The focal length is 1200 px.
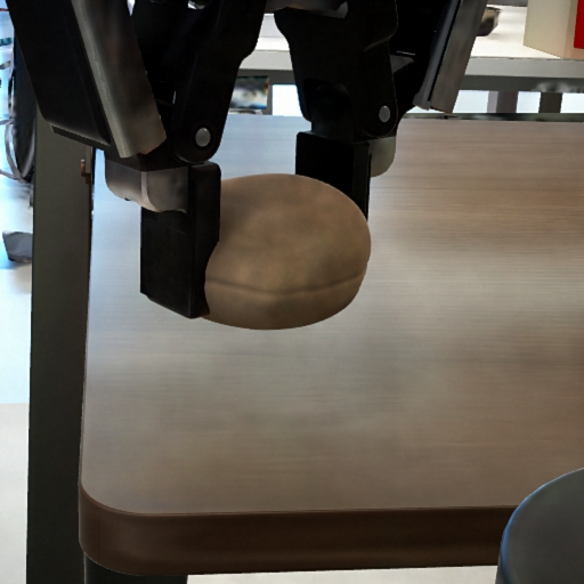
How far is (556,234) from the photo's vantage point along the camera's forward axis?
19.01 inches

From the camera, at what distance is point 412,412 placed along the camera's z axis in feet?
1.033

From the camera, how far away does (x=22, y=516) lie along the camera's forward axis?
5.324 ft

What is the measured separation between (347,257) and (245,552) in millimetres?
74

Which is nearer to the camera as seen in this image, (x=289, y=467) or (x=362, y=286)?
(x=289, y=467)

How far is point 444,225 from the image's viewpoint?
48.7 centimetres

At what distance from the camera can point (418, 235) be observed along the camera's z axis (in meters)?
0.471

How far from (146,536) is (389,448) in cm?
6.7

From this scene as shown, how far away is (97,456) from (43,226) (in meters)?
0.365

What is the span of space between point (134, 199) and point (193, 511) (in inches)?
2.80

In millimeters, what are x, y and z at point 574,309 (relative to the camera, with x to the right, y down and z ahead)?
(93, 6, 398)

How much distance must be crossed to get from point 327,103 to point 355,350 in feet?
0.263

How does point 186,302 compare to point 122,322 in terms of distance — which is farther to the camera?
point 122,322

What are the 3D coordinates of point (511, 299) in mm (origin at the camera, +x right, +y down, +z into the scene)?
(74, 2, 405)

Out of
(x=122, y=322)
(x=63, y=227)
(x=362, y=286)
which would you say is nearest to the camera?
(x=122, y=322)

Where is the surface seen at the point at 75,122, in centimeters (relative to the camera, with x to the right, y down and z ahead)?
(-4.6, -3.6, 25.6)

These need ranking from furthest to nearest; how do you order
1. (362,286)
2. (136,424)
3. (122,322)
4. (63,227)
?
(63,227) > (362,286) > (122,322) > (136,424)

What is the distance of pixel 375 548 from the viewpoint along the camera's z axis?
0.269 meters

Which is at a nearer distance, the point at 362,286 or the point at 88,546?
the point at 88,546

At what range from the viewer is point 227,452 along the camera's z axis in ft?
0.945

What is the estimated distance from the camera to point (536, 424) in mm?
311

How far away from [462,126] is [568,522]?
577 millimetres

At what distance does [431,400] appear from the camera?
32.2cm
